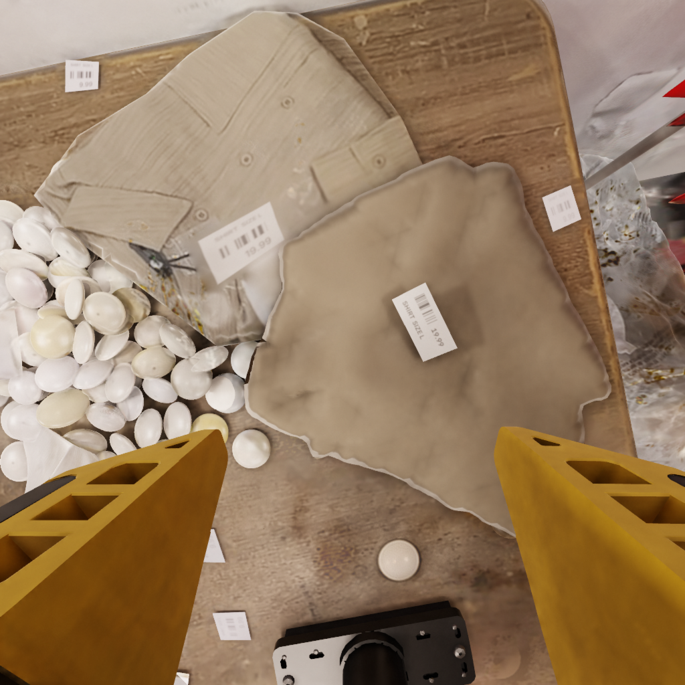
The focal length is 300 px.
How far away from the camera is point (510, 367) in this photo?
302mm

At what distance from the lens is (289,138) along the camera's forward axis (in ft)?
1.010

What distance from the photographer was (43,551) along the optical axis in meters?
0.052

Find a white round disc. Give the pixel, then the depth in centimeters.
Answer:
[191, 389], 29.9 centimeters

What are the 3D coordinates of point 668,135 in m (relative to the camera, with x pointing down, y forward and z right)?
(-0.344, 0.495, 0.542)

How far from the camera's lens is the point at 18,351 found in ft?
0.987

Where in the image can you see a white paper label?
(83, 76)

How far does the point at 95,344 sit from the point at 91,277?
7.4 cm

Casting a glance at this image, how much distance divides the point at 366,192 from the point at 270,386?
0.219m

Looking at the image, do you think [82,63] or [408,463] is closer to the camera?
[408,463]

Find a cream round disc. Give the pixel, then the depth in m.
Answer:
(67, 410), 0.299 m

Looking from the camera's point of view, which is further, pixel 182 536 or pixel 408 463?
pixel 408 463

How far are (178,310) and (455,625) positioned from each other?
426 mm

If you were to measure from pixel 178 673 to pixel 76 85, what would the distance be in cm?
66.3

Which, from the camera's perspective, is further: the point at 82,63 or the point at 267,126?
the point at 82,63

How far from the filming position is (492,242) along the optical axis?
302 millimetres

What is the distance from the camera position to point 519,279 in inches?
11.86

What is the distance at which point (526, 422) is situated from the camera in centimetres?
30.3

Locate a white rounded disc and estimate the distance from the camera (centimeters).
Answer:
(239, 393), 32.2 centimeters

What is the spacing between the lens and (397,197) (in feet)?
0.982

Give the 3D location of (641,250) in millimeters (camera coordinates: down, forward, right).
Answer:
(-240, 777, 778)
